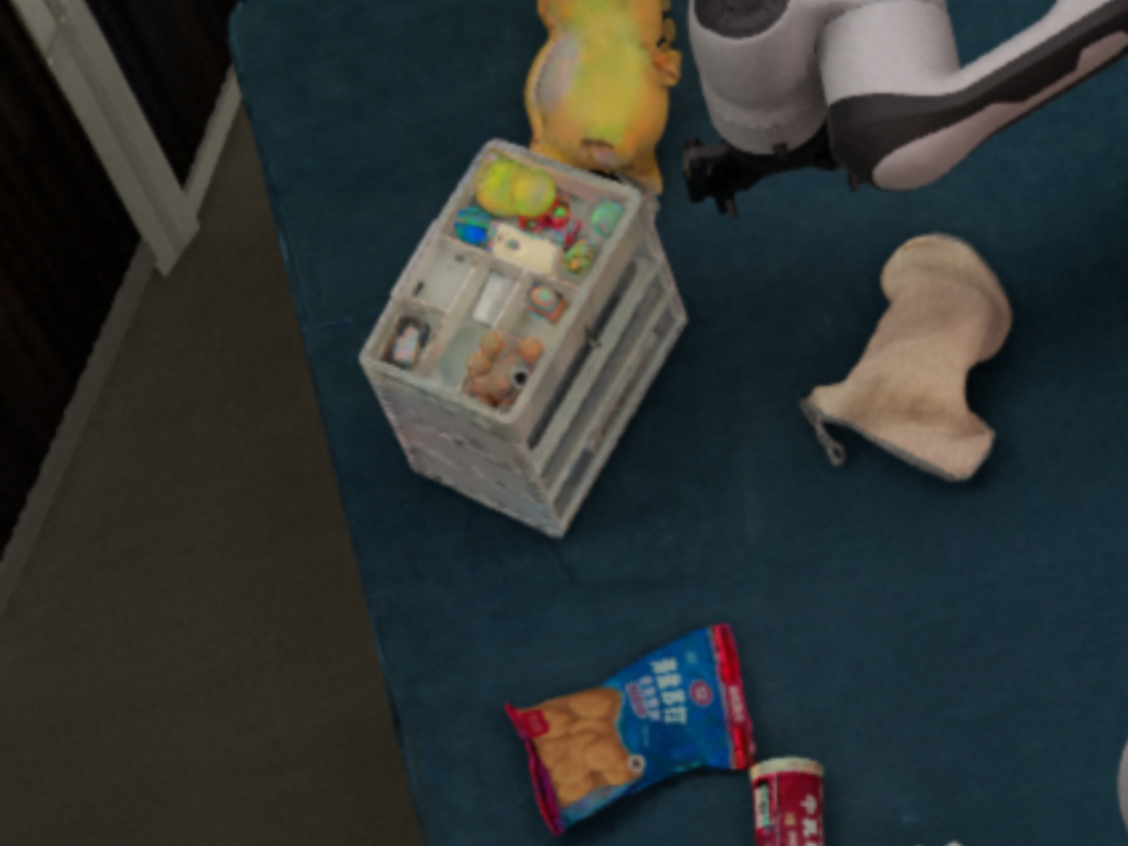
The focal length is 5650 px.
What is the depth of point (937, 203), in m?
4.51
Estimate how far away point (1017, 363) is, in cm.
446.0
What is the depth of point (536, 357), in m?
4.23
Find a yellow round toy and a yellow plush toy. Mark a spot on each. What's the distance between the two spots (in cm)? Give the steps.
Yellow round toy: at (528, 187), depth ~ 427.2 cm
Yellow plush toy: at (591, 113), depth ~ 448.4 cm
Offset across the image ~ 7.7 cm
Depth offset = 448.4 - 427.2 = 21.2 cm
Straight-line distance = sqrt(offset across the image**2 + depth offset**2) = sqrt(7.7**2 + 21.2**2) = 22.6 cm
